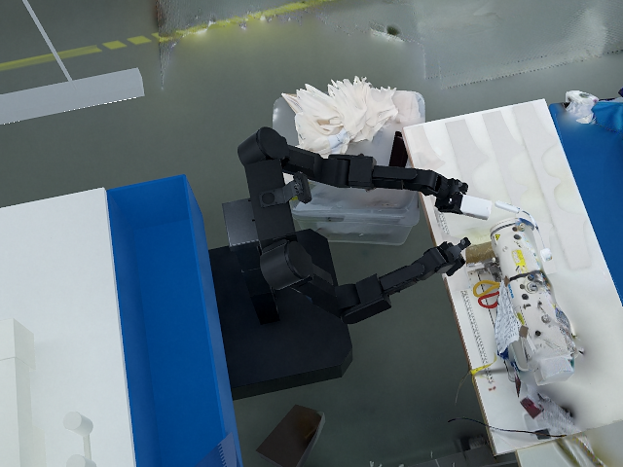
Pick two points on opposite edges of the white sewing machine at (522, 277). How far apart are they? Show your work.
True size ~ 53.1 cm
Edges: (505, 218), (554, 382)
Size in the image = sqrt((554 - 505)**2 + (382 - 218)**2) = 171 px
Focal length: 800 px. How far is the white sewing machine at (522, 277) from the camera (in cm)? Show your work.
Distance from the camera = focal length * true size / size in the image = 800 * 53.1 / 171 = 248.4 cm
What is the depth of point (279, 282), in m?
2.359
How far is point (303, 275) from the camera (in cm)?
234.5
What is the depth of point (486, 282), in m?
2.734
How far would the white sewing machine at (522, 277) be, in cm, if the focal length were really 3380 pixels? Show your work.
Distance from the camera = focal length * true size / size in the image = 3380 * 53.1 / 171 = 1049.6 cm
